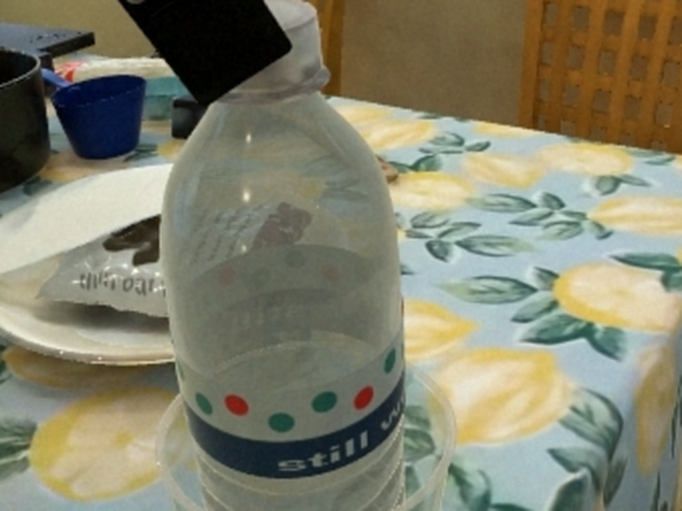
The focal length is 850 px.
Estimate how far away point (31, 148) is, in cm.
69.6
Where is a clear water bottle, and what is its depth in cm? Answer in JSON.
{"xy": [237, 207], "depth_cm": 19.8}
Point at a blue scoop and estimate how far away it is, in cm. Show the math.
Pixel: (91, 116)
Edge pixels: (56, 113), (141, 120)
Size in pixels = sqrt((141 - 56)^2 + (120 - 113)^2) = 85 px
True size ≈ 7.1 cm
Depth = focal length * true size / size in pixels = 850 * 7.1 / 85 = 71.0 cm
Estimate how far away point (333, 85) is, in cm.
161.3
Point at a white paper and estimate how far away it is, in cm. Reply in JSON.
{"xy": [140, 194], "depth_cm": 51.2}
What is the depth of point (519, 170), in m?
0.704
